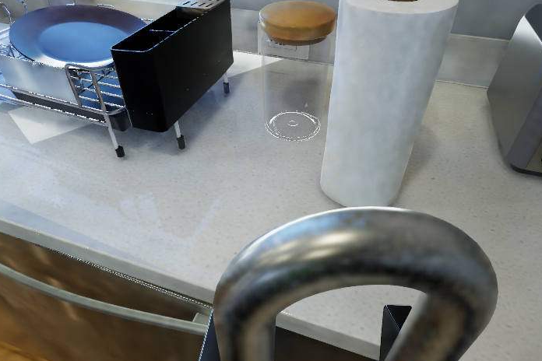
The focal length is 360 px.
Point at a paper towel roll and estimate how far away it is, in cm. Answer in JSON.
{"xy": [374, 19], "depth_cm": 35.6}
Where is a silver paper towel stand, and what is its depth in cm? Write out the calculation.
Location: (439, 321)
Edges: (215, 332), (482, 332)
Span in pixels = 482 - 215 = 267 px
True span: about 3.5 cm
Depth = focal length * true span / span in pixels = 360 * 3.5 / 267 = 4.7 cm
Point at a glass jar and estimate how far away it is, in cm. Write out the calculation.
Location: (293, 119)
Edges: (262, 85), (325, 88)
Span in pixels = sqrt((325 - 262)^2 + (88 - 85)^2) = 63 px
True span: about 10.5 cm
Depth = focal length * true span / span in pixels = 360 * 10.5 / 63 = 60.0 cm
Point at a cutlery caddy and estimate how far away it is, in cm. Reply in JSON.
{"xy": [146, 75], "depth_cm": 49.7}
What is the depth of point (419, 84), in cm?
40.0
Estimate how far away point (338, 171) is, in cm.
49.5
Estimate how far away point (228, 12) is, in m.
0.68
